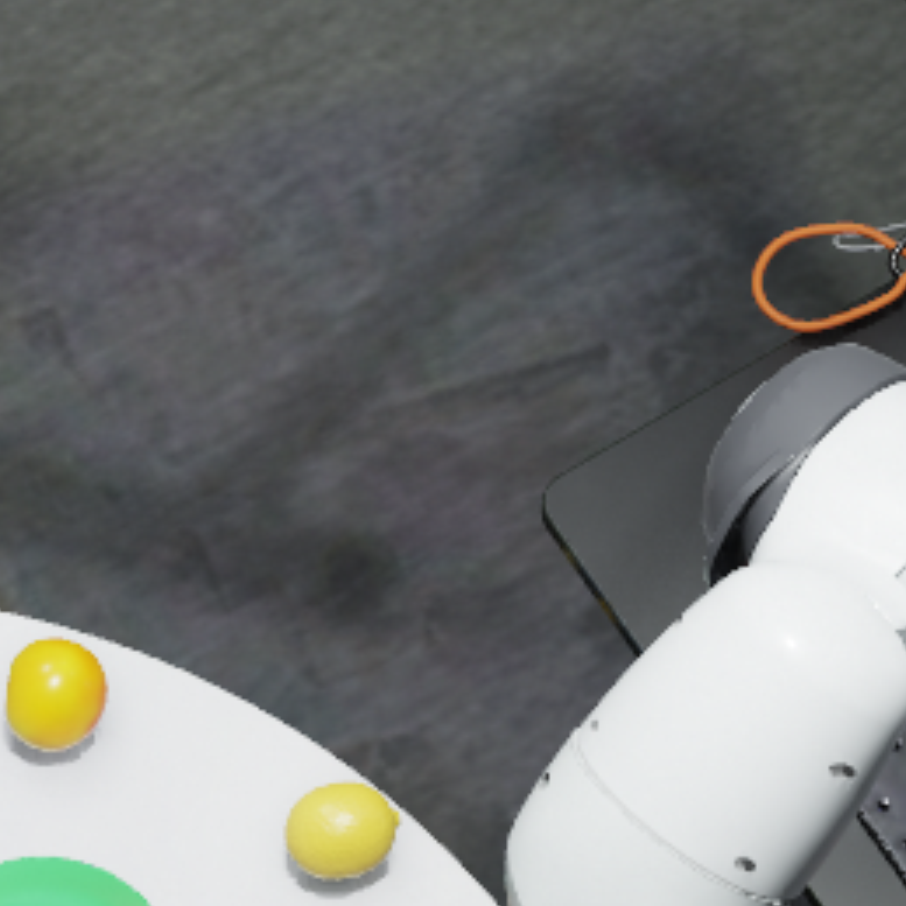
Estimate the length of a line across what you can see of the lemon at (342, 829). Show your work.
True span ~ 6.3 cm
Edge pixels: (283, 829), (398, 829)
Span in pixels = 398 - 283 = 115 px
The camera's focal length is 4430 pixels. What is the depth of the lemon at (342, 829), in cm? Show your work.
Distance = focal length * true span / span in pixels = 4430 * 6.3 / 115 = 242.7 cm
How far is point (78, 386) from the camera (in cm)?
338.9
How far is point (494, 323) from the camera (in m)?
3.378
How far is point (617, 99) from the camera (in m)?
3.436
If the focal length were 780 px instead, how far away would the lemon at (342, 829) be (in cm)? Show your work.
Distance = focal length * true span / span in pixels = 780 * 6.3 / 115 = 42.7 cm
